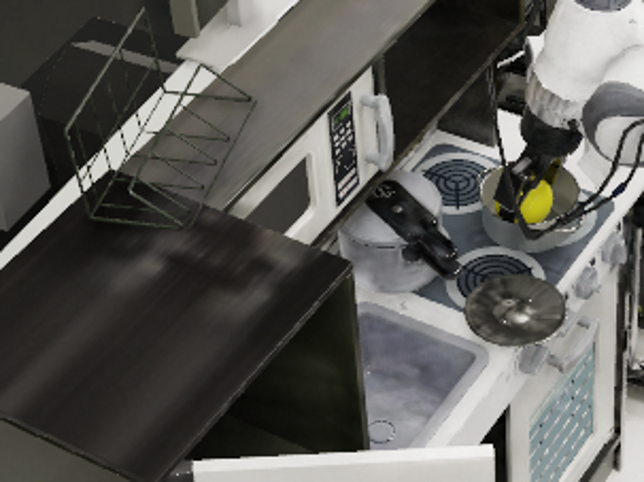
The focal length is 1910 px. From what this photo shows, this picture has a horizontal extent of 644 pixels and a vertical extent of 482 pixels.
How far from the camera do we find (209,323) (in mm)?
1708

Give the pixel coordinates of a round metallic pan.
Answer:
(487, 315)

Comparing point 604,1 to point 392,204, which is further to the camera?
point 392,204

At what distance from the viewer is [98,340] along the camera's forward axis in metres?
1.702

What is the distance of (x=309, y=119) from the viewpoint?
1.914 metres

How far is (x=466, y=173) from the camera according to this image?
2.403 m

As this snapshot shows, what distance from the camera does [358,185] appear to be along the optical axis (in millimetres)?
2067

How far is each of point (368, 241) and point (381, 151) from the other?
18.1cm

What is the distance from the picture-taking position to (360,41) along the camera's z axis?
6.583ft

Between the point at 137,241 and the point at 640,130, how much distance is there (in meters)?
0.547

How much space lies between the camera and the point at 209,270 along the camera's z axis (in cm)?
176.0

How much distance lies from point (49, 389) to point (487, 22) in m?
0.852

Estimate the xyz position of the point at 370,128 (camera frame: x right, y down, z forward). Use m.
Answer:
(0.052, -0.121, 2.048)

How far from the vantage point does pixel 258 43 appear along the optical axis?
2.018 m

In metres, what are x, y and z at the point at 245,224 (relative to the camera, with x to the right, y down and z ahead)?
(-0.072, -0.016, 1.804)

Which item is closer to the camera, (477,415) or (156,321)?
(156,321)

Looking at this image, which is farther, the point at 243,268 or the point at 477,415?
the point at 477,415

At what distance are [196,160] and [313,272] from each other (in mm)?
207
